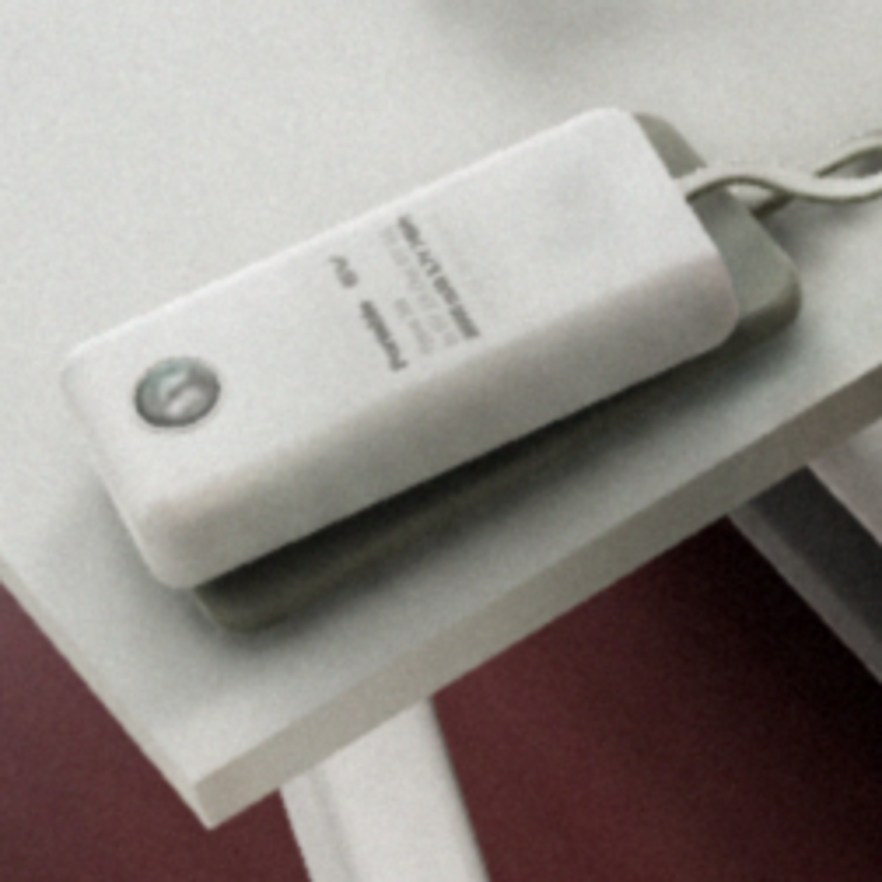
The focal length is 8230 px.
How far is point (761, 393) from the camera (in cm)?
192.1
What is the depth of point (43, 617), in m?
1.935
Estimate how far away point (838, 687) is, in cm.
279.5
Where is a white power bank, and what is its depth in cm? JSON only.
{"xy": [390, 309], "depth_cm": 190.5}
